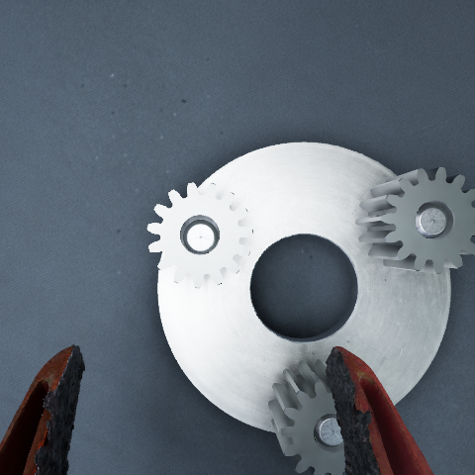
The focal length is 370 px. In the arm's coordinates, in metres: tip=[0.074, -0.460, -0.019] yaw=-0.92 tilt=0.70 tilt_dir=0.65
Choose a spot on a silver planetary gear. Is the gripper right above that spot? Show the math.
Silver planetary gear: at (211, 261)
Going straight down, the gripper lands at: (205, 315)
Offset right in the picture ≈ 0.003 m
Offset up in the picture ≈ 0.027 m
Picture right, in the arm's axes = (cos(yaw), sin(yaw)) = (cos(-0.92), sin(-0.92)) = (0.606, -0.796)
Picture up, in the arm's axes = (-sin(yaw), cos(yaw)) = (0.796, 0.606)
Move = offset right · picture right + offset up · picture up = 0.003 · (0.606, -0.796) + 0.027 · (0.796, 0.606) = (0.023, 0.014) m
New position = tip + move = (0.074, -0.460) + (0.023, 0.014) = (0.097, -0.446) m
Distance to move = √(0.023² + 0.014²) = 0.027 m
Lined up (within 0.02 m)? 0.027 ≥ 0.02, so no
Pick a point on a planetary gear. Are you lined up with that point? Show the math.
Planetary gear: at (397, 205)
Going straight down, the gripper lands at: (205, 315)
Offset right in the picture ≈ 0.076 m
Offset up in the picture ≈ 0.049 m
Picture right, in the arm's axes = (cos(yaw), sin(yaw)) = (cos(-0.92), sin(-0.92)) = (0.606, -0.796)
Picture up, in the arm's axes = (-sin(yaw), cos(yaw)) = (0.796, 0.606)
Move = offset right · picture right + offset up · picture up = 0.076 · (0.606, -0.796) + 0.049 · (0.796, 0.606) = (0.085, -0.031) m
New position = tip + move = (0.074, -0.460) + (0.085, -0.031) = (0.159, -0.491) m
Distance to move = √(0.085² + (-0.031)²) = 0.090 m
Lined up (within 0.02 m)? 0.090 ≥ 0.02, so no
